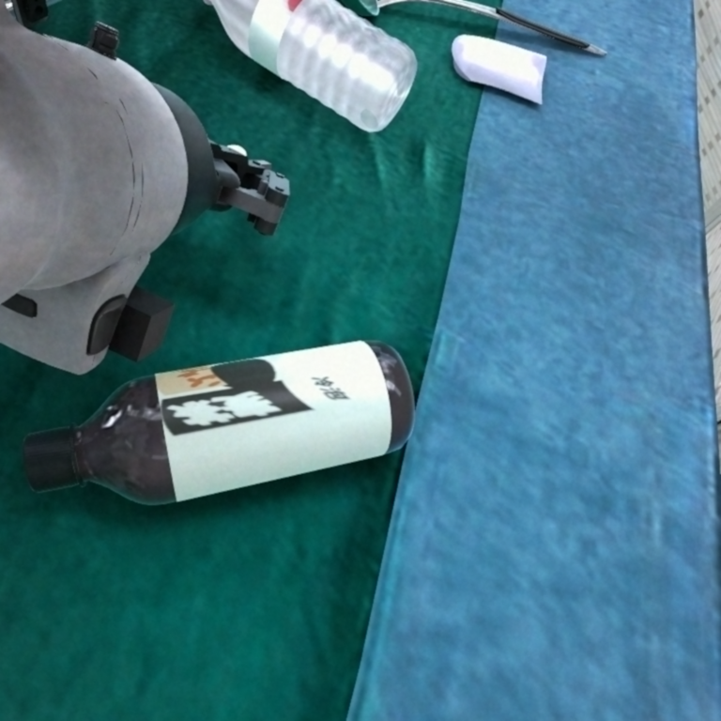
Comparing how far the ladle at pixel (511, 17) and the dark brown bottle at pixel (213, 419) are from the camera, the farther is the ladle.
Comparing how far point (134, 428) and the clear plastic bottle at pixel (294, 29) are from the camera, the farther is the clear plastic bottle at pixel (294, 29).
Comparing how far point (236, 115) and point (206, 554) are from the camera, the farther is point (236, 115).
